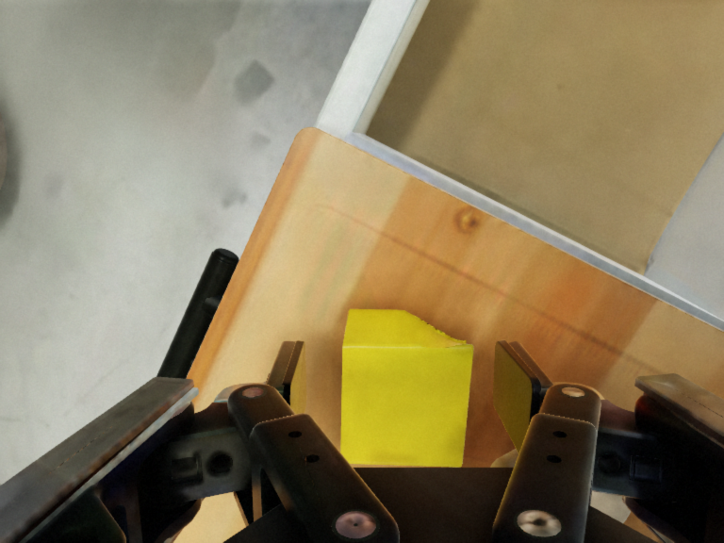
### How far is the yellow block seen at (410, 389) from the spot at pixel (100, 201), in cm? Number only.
73.1

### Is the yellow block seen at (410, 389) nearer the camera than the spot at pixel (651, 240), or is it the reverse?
yellow block seen at (410, 389)

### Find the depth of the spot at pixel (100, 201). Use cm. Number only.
78.2

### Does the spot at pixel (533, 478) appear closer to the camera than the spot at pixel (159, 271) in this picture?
yes

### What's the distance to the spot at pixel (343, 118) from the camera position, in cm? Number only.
18.6

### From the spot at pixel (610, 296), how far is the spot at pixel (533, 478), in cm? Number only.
11.1

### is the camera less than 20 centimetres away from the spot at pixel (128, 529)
yes

